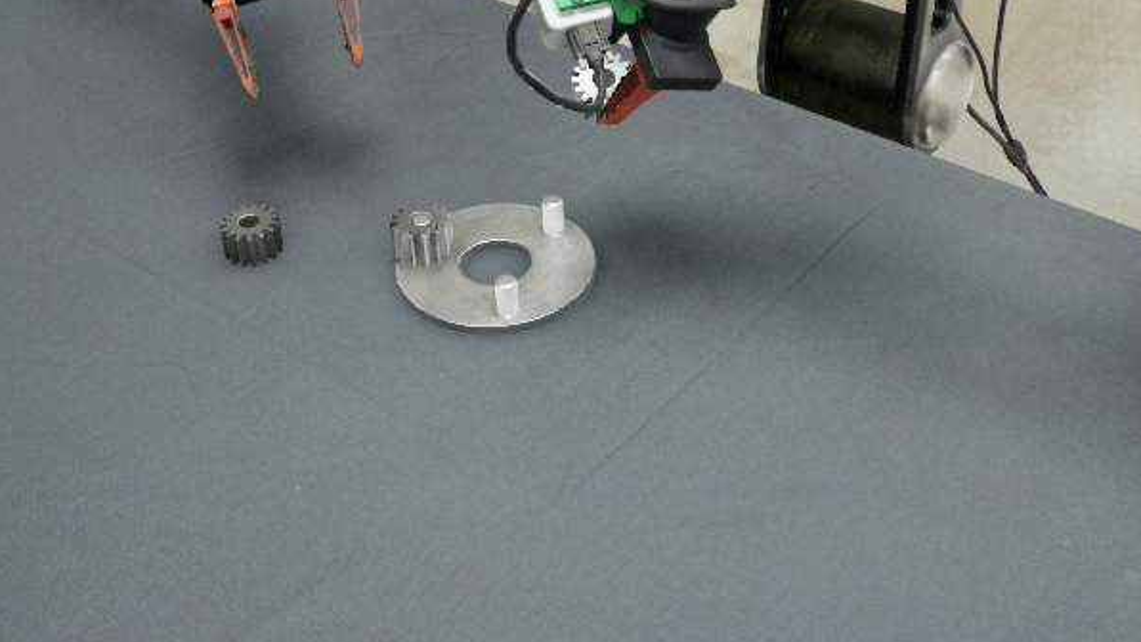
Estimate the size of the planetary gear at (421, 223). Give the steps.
Real size ≈ 4.3 cm
Opposite edges: (421, 201), (421, 261)
Size in the image = 261 - 201 = 60 px
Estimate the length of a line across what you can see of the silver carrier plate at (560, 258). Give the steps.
Real size ≈ 13.6 cm
Opposite edges: (397, 283), (593, 255)
Size in the image = sqrt((593 - 397)^2 + (283 - 255)^2) = 198 px
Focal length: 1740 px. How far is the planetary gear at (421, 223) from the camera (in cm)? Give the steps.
Depth = focal length * real size / size in the image = 1740 * 4.3 / 60 = 124.7 cm
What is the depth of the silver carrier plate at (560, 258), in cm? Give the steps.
Depth = focal length * real size / size in the image = 1740 * 13.6 / 198 = 119.5 cm
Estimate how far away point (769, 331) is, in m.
1.13
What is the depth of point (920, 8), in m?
1.57
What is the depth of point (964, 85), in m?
1.67
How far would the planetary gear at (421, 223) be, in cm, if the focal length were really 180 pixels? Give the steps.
Depth = focal length * real size / size in the image = 180 * 4.3 / 60 = 12.9 cm
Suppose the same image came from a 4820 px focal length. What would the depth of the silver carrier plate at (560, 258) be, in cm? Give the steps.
Depth = focal length * real size / size in the image = 4820 * 13.6 / 198 = 331.1 cm
